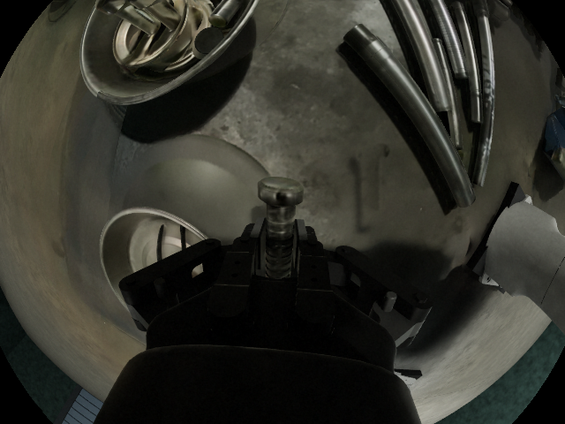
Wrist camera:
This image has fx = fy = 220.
the ribbed metal shaft at (448, 38) depth from viewpoint (inches): 5.9
pixel (335, 190) distance from lens (inches): 9.5
the threaded metal bolt at (282, 202) vs the thin metal rod at (478, 116) farther: thin metal rod
